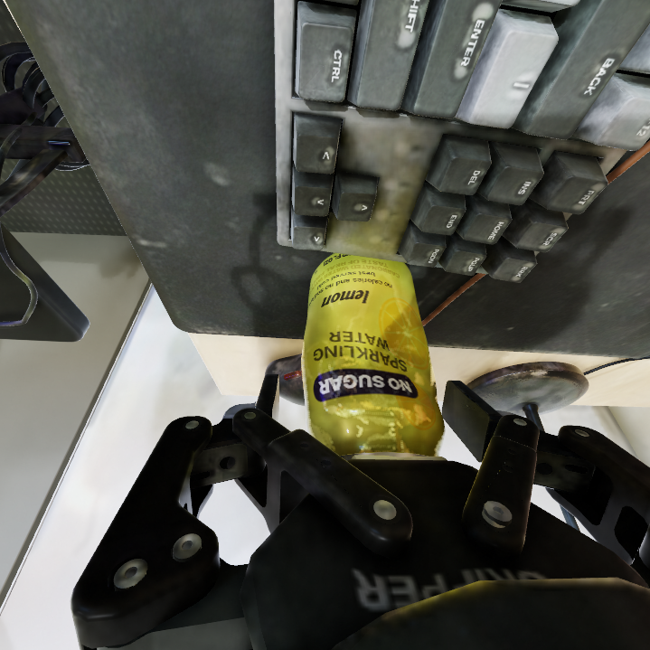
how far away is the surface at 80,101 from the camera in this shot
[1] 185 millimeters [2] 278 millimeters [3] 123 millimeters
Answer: 3
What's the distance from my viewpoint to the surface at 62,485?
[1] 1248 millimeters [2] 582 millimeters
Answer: 2
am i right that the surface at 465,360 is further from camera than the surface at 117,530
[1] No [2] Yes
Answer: 2
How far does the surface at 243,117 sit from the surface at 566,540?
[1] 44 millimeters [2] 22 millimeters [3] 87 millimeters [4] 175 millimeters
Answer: 4
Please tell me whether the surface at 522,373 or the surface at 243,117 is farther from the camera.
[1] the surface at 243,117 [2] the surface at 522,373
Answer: 2
